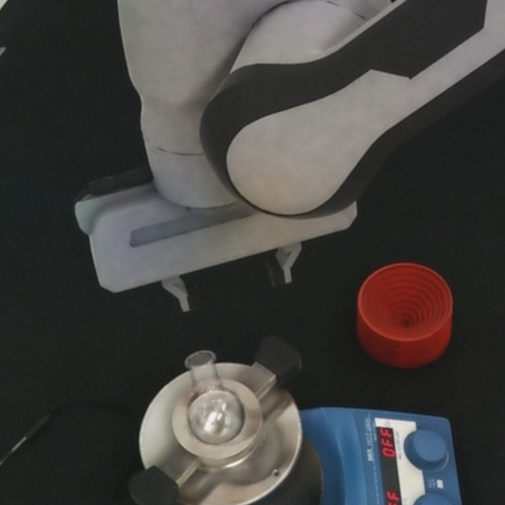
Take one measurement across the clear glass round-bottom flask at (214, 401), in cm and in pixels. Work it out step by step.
True size: about 7.8 cm
Edge pixels: (213, 352), (216, 444)
Size in pixels = sqrt((216 - 213)^2 + (444 - 352)^2) = 92 px
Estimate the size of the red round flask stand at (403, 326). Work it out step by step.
True size: about 10.7 cm
Edge pixels: (402, 367), (406, 263)
Size in pixels = sqrt((406 - 402)^2 + (367 - 263)^2) = 104 px
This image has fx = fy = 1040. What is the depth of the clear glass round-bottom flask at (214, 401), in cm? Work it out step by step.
Distance from the camera = focal length * true size / size in pixels = 1040 * 7.8 / 92 = 88.2 cm
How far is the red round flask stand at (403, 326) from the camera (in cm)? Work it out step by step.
Distance from the camera = focal length * true size / size in pixels = 1040 * 10.7 / 104 = 107.0 cm
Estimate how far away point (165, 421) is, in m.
0.92
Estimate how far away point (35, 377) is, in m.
1.08
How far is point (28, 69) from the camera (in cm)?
138.2
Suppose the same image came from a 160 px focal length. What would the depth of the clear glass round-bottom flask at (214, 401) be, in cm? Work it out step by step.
Distance from the camera = focal length * true size / size in pixels = 160 * 7.8 / 92 = 13.6 cm
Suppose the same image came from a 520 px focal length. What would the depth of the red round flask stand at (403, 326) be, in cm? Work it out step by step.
Distance from the camera = focal length * true size / size in pixels = 520 * 10.7 / 104 = 53.5 cm
